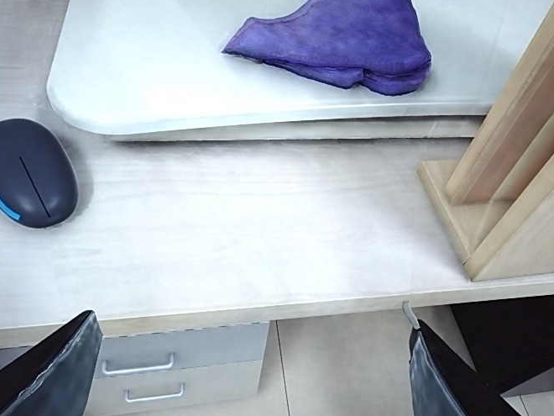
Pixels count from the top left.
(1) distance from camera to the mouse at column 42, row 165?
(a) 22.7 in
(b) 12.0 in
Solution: (b)
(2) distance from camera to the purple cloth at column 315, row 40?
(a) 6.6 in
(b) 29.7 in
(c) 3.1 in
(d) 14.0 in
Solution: (d)
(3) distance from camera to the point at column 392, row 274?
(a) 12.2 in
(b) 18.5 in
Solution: (a)
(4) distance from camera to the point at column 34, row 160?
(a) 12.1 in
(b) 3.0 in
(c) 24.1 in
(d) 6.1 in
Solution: (a)
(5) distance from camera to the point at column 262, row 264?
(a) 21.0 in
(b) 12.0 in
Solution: (b)
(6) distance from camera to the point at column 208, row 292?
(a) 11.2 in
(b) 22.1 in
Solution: (a)
